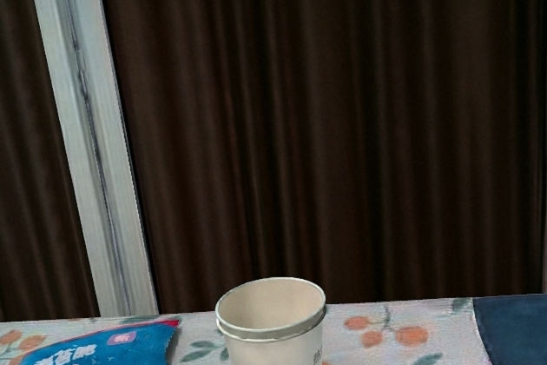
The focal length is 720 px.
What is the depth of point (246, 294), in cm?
49.6
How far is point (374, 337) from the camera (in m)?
0.58
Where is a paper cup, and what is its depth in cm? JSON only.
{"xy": [241, 308], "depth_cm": 49.5}
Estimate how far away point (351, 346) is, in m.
0.57
